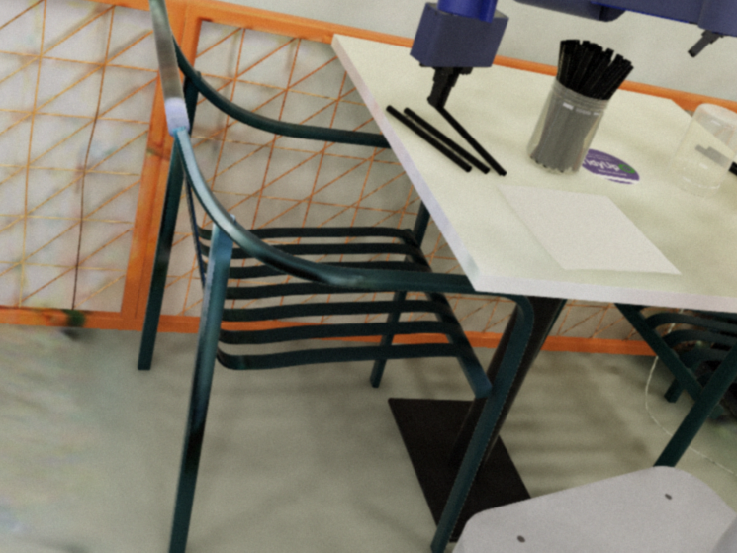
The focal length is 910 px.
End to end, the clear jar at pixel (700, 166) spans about 0.5 feet.
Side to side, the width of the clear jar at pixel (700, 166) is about 0.3 feet.
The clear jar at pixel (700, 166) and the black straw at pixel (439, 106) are 1.5 feet apart.
